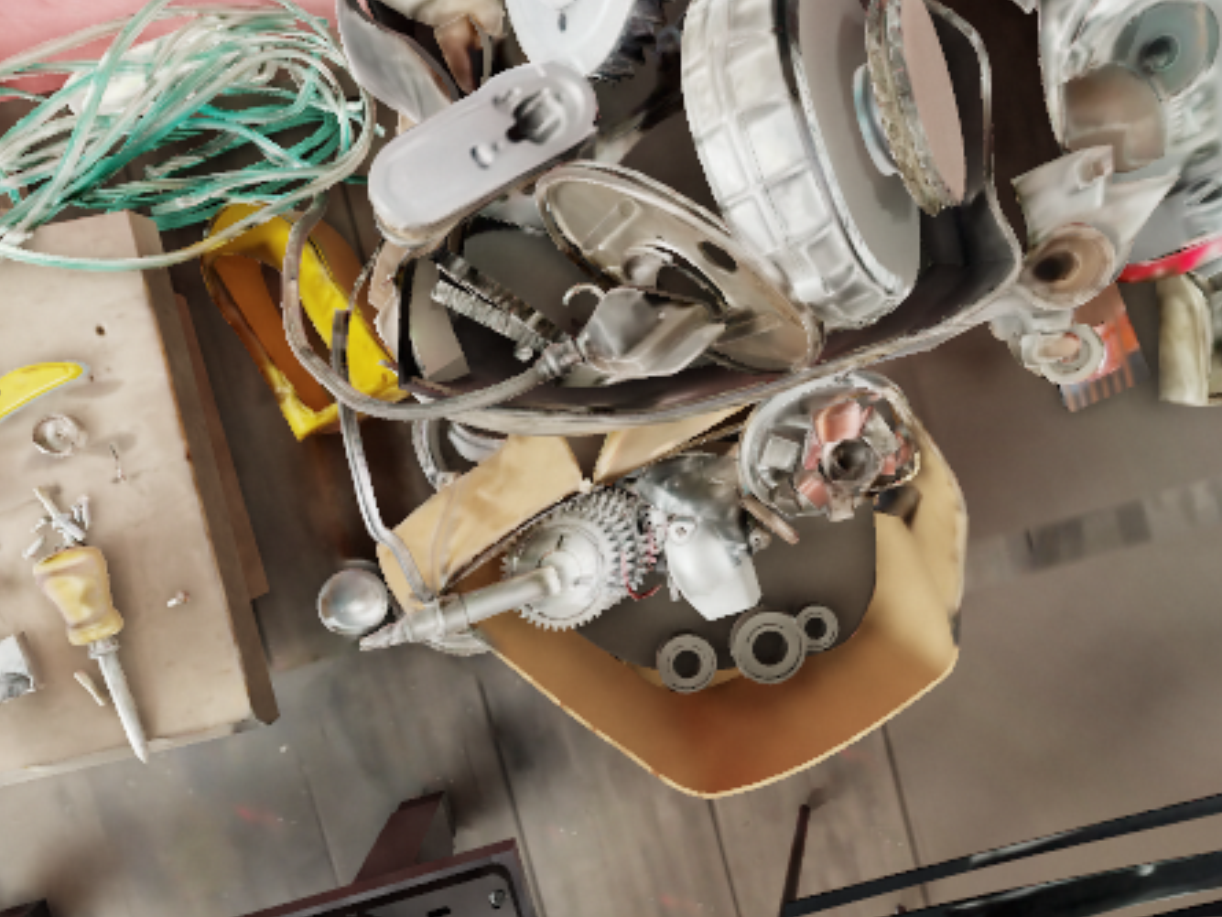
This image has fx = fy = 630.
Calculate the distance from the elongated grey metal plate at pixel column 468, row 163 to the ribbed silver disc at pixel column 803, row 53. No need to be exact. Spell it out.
Sixteen centimetres.
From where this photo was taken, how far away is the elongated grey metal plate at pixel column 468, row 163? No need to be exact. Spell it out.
Thirty centimetres.
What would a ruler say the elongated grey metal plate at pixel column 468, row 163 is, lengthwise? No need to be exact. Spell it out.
Twelve centimetres.
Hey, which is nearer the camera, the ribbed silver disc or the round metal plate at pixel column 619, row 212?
The ribbed silver disc.
